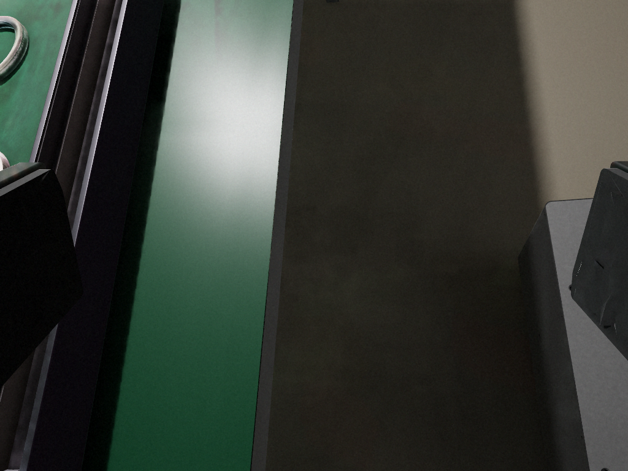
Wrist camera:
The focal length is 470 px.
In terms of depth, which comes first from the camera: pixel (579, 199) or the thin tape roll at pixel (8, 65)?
The thin tape roll at pixel (8, 65)
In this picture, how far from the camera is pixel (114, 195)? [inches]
14.0 in
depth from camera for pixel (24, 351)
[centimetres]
7.0 cm
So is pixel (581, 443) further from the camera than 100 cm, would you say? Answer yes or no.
No
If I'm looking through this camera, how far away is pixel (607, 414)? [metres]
0.646 m
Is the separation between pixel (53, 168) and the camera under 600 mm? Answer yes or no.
Yes
